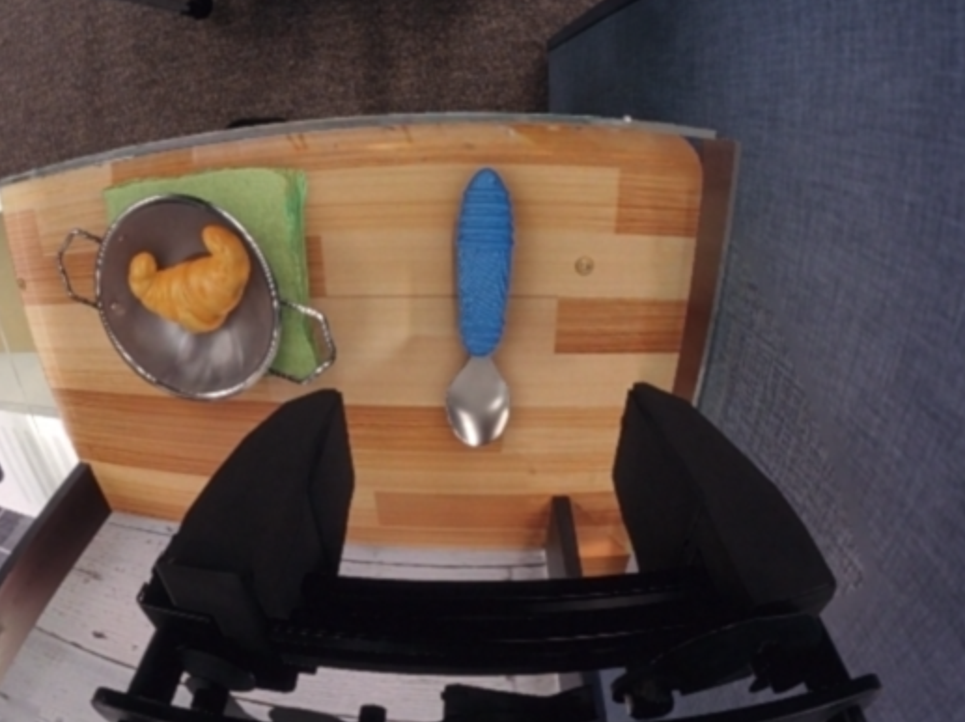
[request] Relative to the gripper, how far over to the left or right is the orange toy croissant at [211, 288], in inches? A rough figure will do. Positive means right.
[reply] -4
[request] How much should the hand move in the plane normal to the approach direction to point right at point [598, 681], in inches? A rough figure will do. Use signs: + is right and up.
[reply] (2, -6)
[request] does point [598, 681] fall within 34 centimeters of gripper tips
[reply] yes
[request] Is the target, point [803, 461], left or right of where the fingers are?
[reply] right
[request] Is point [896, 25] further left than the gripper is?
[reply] no
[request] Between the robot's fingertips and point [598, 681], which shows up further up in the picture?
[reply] the robot's fingertips
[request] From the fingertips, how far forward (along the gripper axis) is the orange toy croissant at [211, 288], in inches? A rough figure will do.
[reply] 4
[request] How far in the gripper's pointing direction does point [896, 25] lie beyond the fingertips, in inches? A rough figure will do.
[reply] 2
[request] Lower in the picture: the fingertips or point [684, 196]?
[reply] the fingertips
